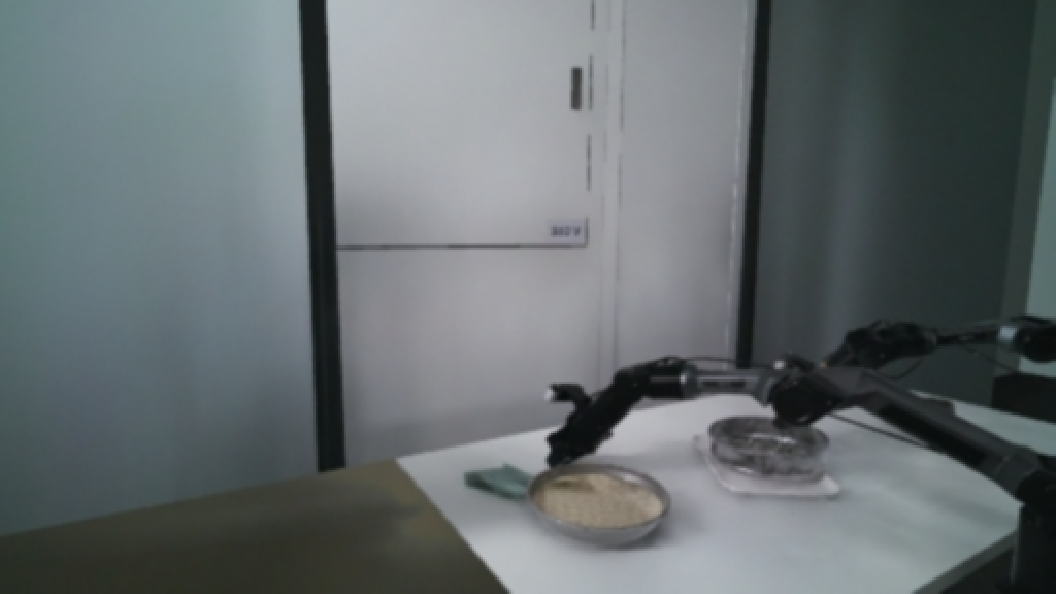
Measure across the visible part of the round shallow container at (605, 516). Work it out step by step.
Real span ~ 20.8 cm
Edges: (530, 504), (670, 504)
Apparent span = 670 - 530 = 140 px
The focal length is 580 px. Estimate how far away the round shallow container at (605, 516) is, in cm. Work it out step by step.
Distance = focal length * real span / apparent span = 580 * 20.8 / 140 = 86.2 cm
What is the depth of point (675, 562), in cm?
76.2
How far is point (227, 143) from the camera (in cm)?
124.1
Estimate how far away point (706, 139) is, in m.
2.015
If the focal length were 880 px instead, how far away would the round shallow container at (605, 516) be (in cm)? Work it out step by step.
Distance = focal length * real span / apparent span = 880 * 20.8 / 140 = 130.7 cm
